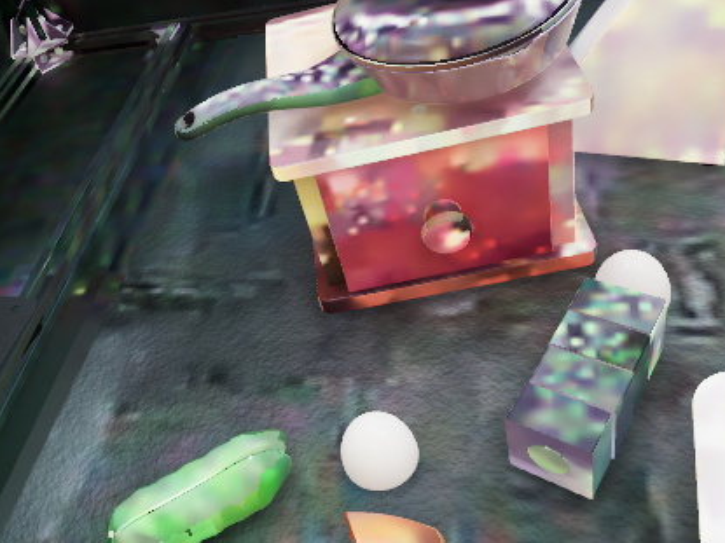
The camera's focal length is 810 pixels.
Operator: the drawer at x=493, y=192 broader than 14 cm
Answer yes or no.
Robot: No.
